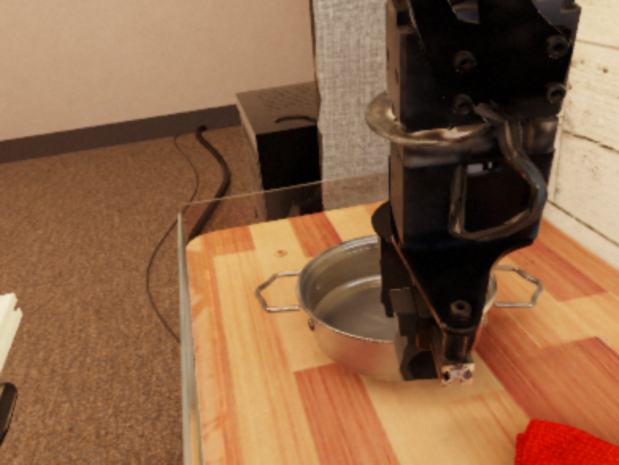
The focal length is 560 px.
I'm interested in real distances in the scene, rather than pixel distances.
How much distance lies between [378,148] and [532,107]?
0.303 m

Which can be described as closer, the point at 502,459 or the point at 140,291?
the point at 502,459

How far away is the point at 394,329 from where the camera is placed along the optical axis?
295mm

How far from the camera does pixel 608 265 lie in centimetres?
33.5

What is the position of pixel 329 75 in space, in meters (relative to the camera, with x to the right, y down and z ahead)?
(0.015, -0.120, 0.430)

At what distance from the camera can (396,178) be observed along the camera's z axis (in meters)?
0.192

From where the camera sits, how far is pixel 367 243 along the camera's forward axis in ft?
1.068

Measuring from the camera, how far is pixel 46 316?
129.4 cm

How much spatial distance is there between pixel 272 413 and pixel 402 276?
3.32 inches

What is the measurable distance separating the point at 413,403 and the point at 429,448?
2.5 centimetres

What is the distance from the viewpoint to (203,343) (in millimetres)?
301

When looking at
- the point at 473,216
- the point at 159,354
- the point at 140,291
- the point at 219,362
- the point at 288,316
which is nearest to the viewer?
the point at 473,216

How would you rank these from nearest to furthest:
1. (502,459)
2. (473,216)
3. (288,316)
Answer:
(473,216), (502,459), (288,316)

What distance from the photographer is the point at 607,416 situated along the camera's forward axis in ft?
0.778

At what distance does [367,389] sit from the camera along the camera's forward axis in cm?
26.1

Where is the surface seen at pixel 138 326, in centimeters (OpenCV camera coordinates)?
(-37.7, 20.7, 122.9)

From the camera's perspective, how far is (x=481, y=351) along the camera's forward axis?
27.8 cm

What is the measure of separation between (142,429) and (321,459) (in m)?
0.823

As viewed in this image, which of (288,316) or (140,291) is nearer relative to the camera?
(288,316)

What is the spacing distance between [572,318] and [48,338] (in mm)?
1176

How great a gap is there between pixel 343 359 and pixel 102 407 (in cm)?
88.3

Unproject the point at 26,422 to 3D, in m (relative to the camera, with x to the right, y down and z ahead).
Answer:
(-0.508, 0.342, 0.993)

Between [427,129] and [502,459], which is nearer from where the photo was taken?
[427,129]
